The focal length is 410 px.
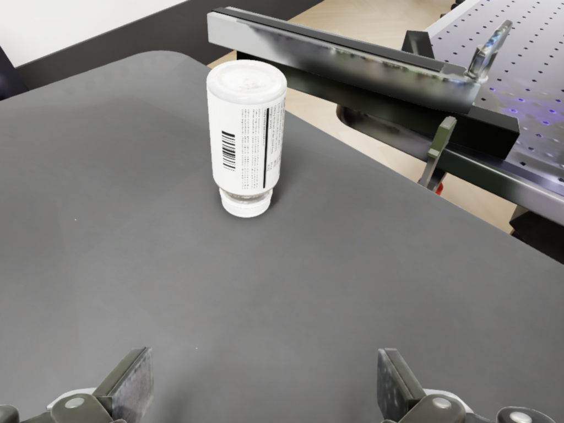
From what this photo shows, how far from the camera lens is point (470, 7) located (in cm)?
68.9

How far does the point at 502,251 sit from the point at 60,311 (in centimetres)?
30.9

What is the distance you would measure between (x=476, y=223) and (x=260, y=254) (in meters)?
0.176

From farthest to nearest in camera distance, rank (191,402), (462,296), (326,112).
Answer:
(326,112) → (462,296) → (191,402)

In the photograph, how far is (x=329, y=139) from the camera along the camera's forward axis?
397 mm

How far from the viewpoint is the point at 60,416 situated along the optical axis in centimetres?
10.6

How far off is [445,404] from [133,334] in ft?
0.627

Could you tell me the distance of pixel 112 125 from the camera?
388 mm

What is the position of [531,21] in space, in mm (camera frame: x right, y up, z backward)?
(382, 291, -634)

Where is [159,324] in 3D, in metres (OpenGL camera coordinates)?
(-0.075, -0.069, -0.253)

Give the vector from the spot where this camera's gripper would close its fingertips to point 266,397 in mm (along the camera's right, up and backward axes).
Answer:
(-2, -43, -56)

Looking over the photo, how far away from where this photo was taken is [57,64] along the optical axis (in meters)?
1.352

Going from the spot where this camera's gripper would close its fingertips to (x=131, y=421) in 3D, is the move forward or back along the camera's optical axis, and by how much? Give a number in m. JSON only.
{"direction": "back", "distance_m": 0.036}

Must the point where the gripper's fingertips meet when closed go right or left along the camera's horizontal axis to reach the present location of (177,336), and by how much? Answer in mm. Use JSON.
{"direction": "left", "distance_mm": 56}

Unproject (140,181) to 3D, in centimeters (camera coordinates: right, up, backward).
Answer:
(-11.6, 2.5, -33.8)

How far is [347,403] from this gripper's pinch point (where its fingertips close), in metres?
0.085

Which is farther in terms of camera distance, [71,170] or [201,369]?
[71,170]

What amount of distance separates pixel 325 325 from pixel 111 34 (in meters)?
1.539

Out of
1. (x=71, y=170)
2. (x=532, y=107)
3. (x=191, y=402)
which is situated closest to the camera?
(x=191, y=402)

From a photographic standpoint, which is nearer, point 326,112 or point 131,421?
point 131,421

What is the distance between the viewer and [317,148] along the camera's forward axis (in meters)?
0.385

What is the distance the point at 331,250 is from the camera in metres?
0.302

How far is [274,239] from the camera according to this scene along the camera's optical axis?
1.001 feet

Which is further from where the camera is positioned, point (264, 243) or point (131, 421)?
point (264, 243)

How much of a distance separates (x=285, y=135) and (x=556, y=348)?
0.881 ft

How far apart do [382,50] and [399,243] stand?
0.594ft

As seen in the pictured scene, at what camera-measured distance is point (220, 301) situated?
266mm
